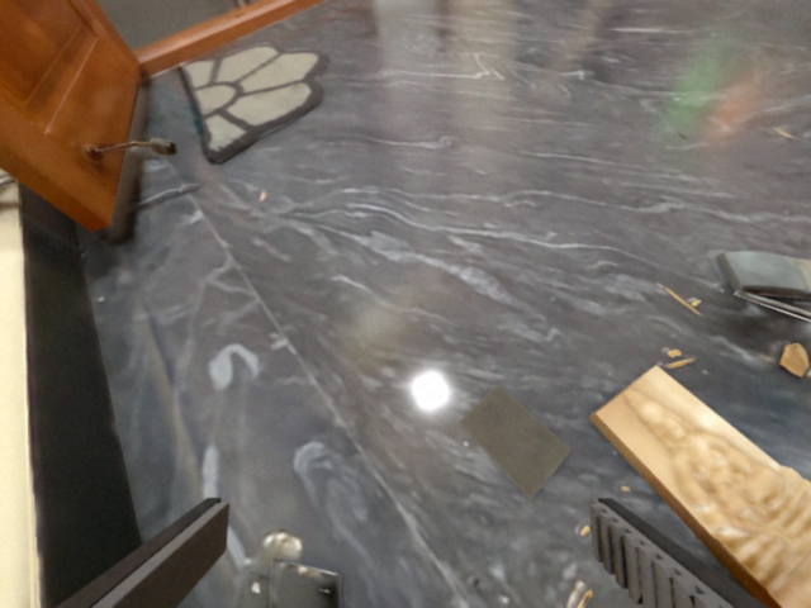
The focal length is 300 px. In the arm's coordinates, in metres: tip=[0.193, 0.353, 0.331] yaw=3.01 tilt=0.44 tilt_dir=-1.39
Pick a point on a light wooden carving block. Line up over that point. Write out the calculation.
Light wooden carving block: pixel (703, 452)
Going straight down, the gripper lands at: (445, 500)
Offset right in the picture ≈ 0.255 m
Offset up in the picture ≈ 0.042 m
Picture right, in the arm's axes = (cos(yaw), sin(yaw)) = (cos(3.01), sin(3.01)) = (-0.991, 0.131)
Picture up, in the arm's axes = (-sin(yaw), cos(yaw)) = (-0.131, -0.991)
Move = offset right × picture right + offset up × picture up = 0.255 × (-0.991, 0.131) + 0.042 × (-0.131, -0.991) = (-0.258, -0.008) m
Target = tip + move = (0.193, 0.353) + (-0.258, -0.008) = (-0.065, 0.345) m
Length of the move = √((-0.258)² + (-0.008)²) = 0.258 m
Lined up already (within 0.02 m)? 0.258 ≥ 0.02, so no
